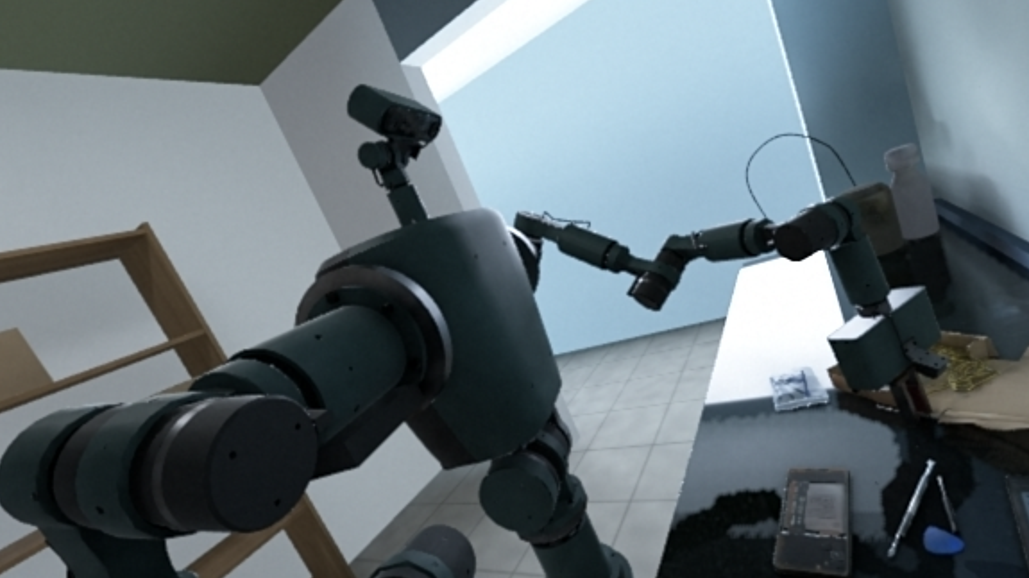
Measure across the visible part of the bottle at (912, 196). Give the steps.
Real size ≈ 24.8 cm
Edges: (899, 146), (923, 236)
Size in pixels = √((923 - 899)² + (236 - 146)²) = 93 px
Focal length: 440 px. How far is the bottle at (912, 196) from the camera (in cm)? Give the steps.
Depth = focal length · real size / size in pixels = 440 · 24.8 / 93 = 117.3 cm
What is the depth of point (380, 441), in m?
0.373
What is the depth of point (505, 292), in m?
0.596
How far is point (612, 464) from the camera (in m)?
2.253
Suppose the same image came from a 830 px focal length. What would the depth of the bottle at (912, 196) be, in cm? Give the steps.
Depth = focal length · real size / size in pixels = 830 · 24.8 / 93 = 221.3 cm
